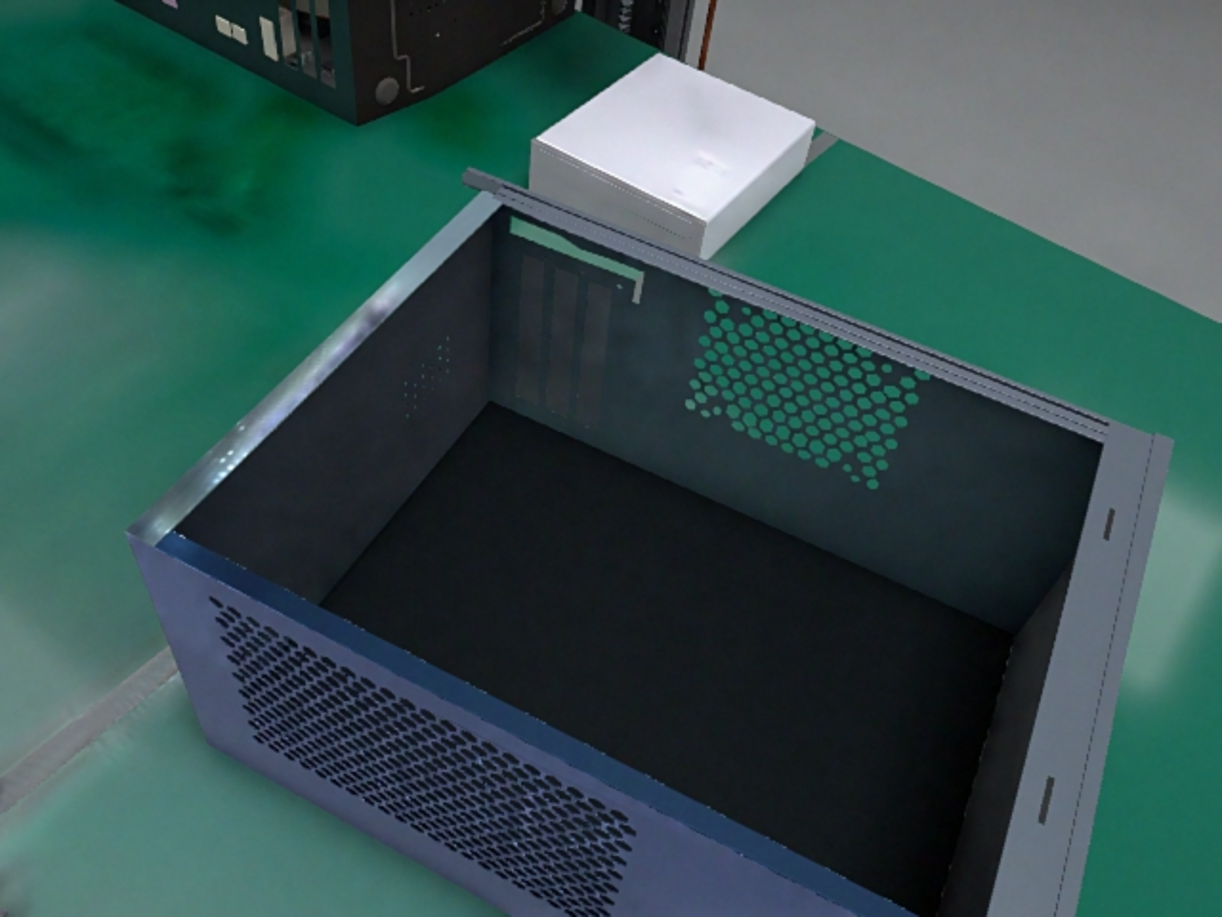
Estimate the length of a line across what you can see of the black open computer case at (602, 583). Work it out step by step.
Actual size: about 33.1 cm
Edge pixels: (222, 437), (1101, 777)
Size in pixels = sqrt((1101 - 222)^2 + (777 - 437)^2) = 942 px
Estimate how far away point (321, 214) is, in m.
0.762
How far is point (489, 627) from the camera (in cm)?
54.6
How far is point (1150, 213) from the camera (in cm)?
223.6
